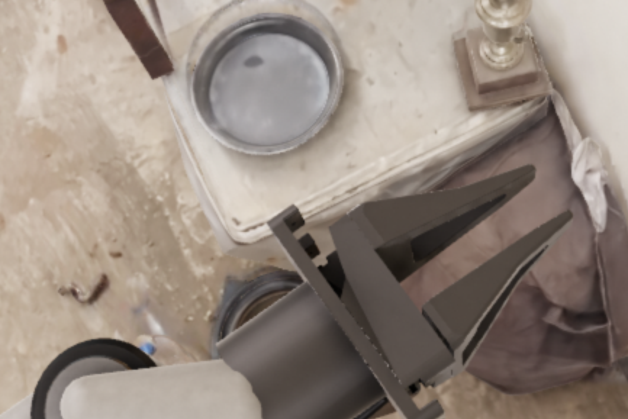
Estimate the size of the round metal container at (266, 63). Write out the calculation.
True size: about 16.2 cm
Edges: (212, 137), (320, 29)
Size in the image = sqrt((320 - 212)^2 + (137 - 29)^2) = 153 px
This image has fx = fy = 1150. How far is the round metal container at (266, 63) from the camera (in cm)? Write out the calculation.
Depth = focal length * true size / size in the image = 1150 * 16.2 / 153 = 121.8 cm
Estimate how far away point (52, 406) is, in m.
0.457
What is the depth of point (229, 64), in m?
1.254
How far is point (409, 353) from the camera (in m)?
0.430
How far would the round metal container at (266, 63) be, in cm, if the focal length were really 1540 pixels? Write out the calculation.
Depth = focal length * true size / size in the image = 1540 * 16.2 / 153 = 163.1 cm
